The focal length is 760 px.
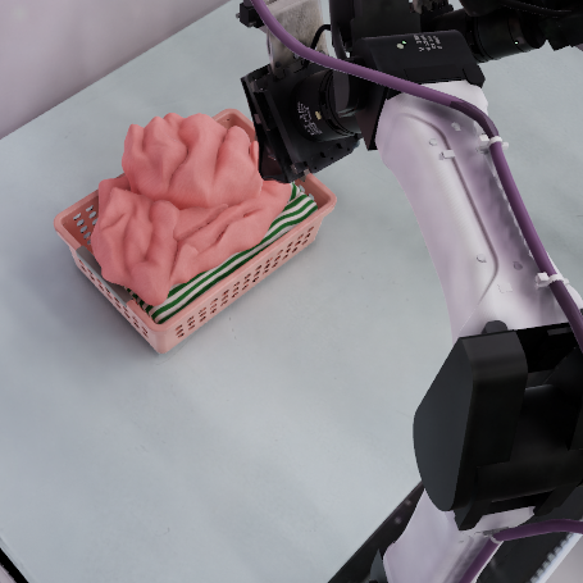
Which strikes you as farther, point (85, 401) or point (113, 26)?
point (113, 26)

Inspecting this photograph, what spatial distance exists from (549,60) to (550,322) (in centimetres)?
94.1

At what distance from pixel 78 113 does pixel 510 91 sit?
0.64 m

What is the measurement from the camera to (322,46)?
0.67 m

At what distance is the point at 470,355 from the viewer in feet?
1.25

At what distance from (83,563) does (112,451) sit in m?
0.12

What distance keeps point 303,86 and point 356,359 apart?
37.9 cm

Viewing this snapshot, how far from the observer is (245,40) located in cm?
117.4

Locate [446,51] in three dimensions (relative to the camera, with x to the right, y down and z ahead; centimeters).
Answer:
(10.0, -15.5, 50.5)

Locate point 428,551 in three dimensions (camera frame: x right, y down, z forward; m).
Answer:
(0.098, 0.186, 0.543)

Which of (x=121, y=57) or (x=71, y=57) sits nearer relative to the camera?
(x=71, y=57)

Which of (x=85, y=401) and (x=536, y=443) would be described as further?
(x=85, y=401)

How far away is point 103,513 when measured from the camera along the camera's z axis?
789 mm

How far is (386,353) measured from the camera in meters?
0.93

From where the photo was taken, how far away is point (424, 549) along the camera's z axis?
21.66 inches

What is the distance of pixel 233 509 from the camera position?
2.648ft

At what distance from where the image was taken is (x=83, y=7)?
1.00 m
